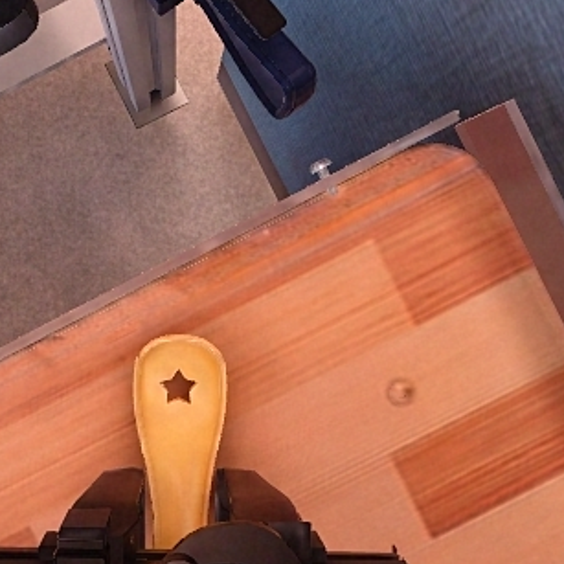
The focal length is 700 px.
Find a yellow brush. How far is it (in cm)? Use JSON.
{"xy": [180, 487], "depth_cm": 19.6}
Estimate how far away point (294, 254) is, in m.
0.211
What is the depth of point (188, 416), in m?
0.198
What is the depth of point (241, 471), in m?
0.189
